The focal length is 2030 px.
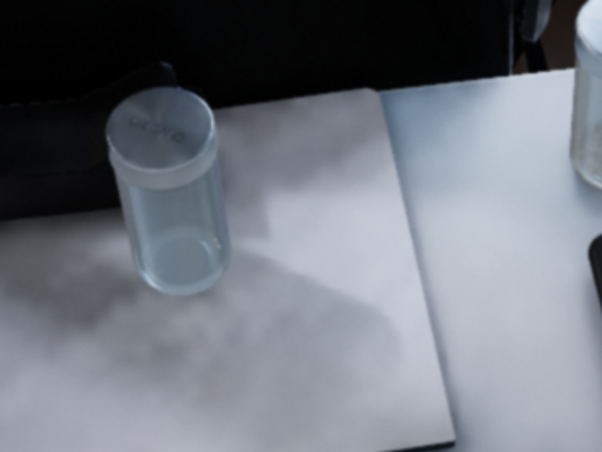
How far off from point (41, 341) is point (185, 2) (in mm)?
172

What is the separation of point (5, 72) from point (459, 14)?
0.212m

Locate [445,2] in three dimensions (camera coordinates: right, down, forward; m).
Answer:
(0.068, -0.105, 0.949)

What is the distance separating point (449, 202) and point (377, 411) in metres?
0.120

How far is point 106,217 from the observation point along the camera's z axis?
0.915 metres

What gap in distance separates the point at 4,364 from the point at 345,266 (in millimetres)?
152

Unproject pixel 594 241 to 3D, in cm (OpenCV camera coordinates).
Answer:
(12.8, 0.7, 88.1)

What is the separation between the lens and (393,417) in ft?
2.757

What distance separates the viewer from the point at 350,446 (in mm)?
833

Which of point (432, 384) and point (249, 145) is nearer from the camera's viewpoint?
point (432, 384)

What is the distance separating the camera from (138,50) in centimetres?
94.0

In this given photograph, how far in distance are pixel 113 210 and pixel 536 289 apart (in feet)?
0.632

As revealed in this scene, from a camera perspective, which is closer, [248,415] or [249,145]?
[248,415]

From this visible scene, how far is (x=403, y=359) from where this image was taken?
0.858 m

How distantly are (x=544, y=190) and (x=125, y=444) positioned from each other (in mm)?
225

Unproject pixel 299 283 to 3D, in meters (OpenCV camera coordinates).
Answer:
(-0.001, 0.025, 0.885)

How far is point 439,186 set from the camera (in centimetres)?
92.2

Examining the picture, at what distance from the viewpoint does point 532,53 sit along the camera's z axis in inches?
72.25

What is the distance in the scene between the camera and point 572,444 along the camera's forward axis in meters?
0.834

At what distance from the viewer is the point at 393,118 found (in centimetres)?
94.9
